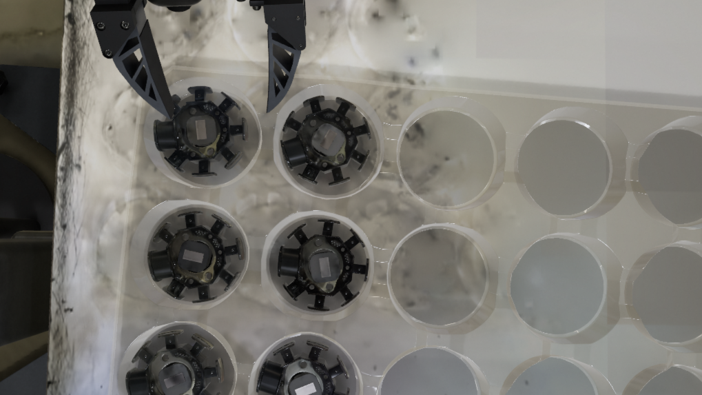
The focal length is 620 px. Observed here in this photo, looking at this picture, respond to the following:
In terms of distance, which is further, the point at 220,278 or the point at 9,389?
the point at 9,389

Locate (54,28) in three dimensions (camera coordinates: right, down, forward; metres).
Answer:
(-0.689, -0.391, 1.439)

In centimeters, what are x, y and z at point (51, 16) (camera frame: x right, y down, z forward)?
(-69.6, -42.1, 144.0)

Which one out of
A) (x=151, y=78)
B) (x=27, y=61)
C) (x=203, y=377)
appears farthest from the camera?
(x=27, y=61)

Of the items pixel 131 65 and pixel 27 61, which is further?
pixel 27 61

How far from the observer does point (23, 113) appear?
4.487ft

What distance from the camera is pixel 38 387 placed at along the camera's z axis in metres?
1.335

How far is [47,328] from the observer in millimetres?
668

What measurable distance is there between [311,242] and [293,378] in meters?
0.129

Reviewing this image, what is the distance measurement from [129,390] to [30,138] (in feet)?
3.505

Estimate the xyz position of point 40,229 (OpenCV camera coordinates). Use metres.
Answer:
(-0.698, 0.073, 1.396)

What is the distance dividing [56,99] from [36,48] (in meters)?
0.162

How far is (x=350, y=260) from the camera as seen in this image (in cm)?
57.0

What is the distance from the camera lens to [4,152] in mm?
1419

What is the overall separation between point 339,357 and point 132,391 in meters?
0.186

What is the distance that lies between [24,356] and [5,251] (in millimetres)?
964

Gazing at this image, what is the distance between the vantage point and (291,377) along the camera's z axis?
565 millimetres

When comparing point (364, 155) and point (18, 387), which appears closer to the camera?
point (364, 155)

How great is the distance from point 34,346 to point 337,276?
111.4cm

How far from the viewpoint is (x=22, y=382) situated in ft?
4.378

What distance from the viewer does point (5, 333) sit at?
1.896ft

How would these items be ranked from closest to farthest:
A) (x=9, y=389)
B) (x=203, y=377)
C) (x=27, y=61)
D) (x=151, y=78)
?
(x=151, y=78) → (x=203, y=377) → (x=9, y=389) → (x=27, y=61)

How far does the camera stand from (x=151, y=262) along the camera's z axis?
0.560 m
